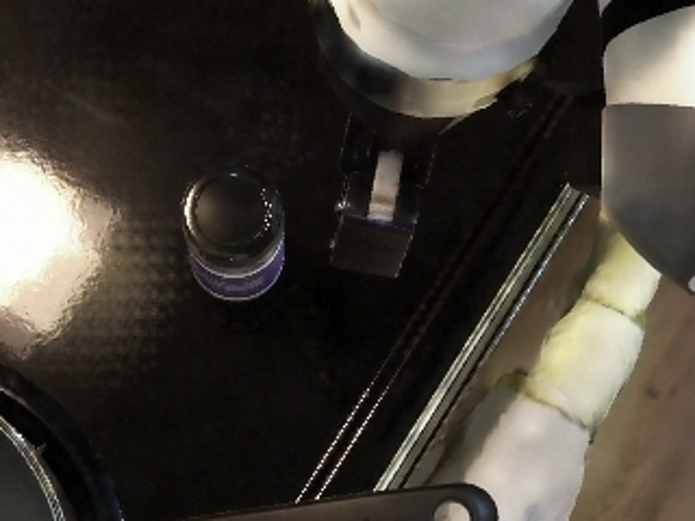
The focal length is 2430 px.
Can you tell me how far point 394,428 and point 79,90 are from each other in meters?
0.23

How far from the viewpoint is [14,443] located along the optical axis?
105.3 centimetres

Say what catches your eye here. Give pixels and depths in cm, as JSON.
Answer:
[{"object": "pale yellow cloth", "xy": [602, 352], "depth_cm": 123.2}]

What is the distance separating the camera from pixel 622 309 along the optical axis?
1241 mm

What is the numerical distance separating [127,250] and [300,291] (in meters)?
0.09

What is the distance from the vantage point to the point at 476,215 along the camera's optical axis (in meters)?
1.19

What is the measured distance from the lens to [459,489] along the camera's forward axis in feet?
3.45

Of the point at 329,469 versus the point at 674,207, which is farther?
the point at 329,469

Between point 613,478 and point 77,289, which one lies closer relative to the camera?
point 77,289

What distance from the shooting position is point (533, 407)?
4.044 ft

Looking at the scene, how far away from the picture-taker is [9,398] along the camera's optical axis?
3.816ft

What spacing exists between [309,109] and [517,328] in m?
0.93

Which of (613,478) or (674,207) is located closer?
(674,207)

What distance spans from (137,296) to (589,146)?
0.38 m

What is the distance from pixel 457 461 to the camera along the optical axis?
1253 mm

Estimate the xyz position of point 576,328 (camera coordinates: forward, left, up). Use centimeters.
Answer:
(123.9, -11.7, -3.5)

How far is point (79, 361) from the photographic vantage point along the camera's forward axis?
3.844 ft

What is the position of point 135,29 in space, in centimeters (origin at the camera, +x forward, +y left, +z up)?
(120.2, 10.5, 11.4)
